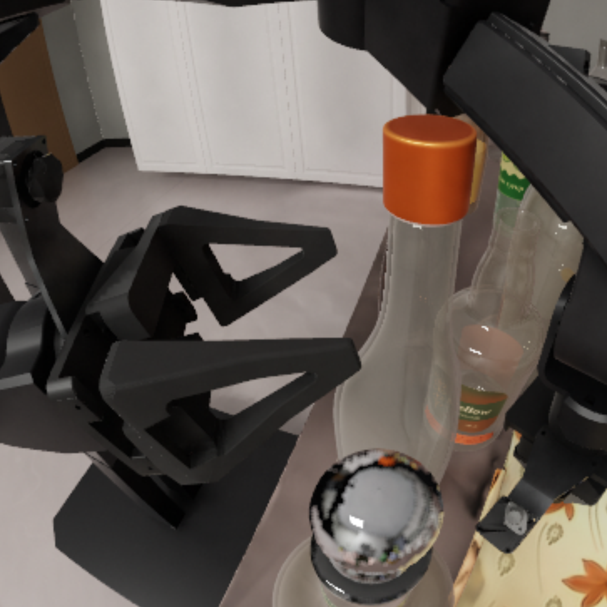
How far from the camera would you say the spot at (564, 121) is? [millimeters] -> 138 mm
How far from the camera would you say the spot at (114, 321) is? [millimeters] -> 145 mm
How far from the camera would you say the spot at (181, 382) is? [millimeters] -> 117 mm
How far from the camera would you say the spot at (519, 116) is? [millimeters] -> 156 mm
How far from the camera would you say the spot at (480, 576) is? [millimeters] -> 244 mm
How far from the camera would you say the spot at (495, 479) is? [millimeters] -> 291 mm
